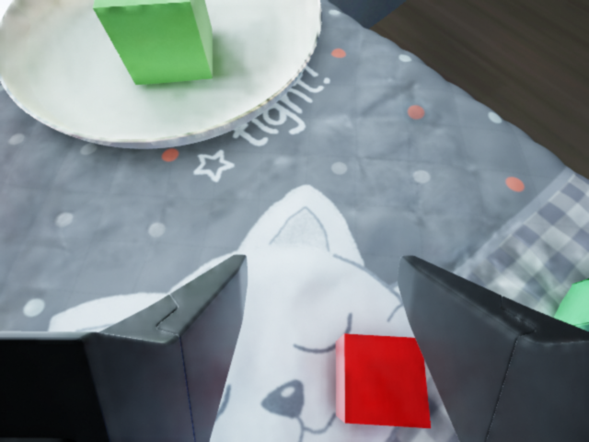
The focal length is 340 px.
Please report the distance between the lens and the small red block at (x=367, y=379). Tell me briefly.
Approximately 12.3 centimeters.
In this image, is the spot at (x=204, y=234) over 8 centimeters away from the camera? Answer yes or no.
Yes
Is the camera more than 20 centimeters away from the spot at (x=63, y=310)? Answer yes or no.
No
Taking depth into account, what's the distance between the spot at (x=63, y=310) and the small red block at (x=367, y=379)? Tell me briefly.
About 14.2 centimeters.
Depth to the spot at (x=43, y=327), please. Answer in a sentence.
The depth is 15.7 centimeters.
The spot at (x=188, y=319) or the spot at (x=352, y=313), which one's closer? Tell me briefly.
The spot at (x=188, y=319), by the look of it.
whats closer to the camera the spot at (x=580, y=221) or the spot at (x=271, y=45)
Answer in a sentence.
The closer one is the spot at (x=580, y=221).
